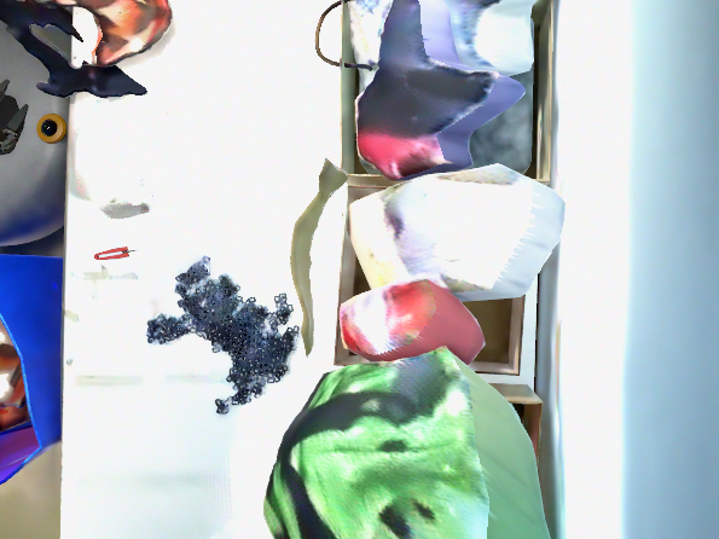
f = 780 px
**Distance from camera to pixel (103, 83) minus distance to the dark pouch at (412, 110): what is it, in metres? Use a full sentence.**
The extra depth of pixel (103, 83) over the dark pouch at (412, 110) is 0.30 meters.

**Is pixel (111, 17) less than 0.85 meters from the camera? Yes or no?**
no

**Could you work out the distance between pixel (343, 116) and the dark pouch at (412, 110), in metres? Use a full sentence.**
A string stretched from pixel (343, 116) to the dark pouch at (412, 110) would measure 0.14 meters.

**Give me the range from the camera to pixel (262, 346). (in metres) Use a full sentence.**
From the lens, pixel (262, 346) is about 1.48 meters away.

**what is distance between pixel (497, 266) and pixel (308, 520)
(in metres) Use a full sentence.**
Pixel (497, 266) and pixel (308, 520) are 0.47 meters apart.

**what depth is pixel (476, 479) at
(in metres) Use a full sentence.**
Pixel (476, 479) appears at a camera distance of 1.05 meters.

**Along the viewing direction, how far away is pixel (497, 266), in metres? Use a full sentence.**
The distance from the camera to pixel (497, 266) is 1.13 meters.

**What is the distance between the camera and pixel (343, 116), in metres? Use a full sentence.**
Pixel (343, 116) lies at roughly 1.31 meters from the camera.

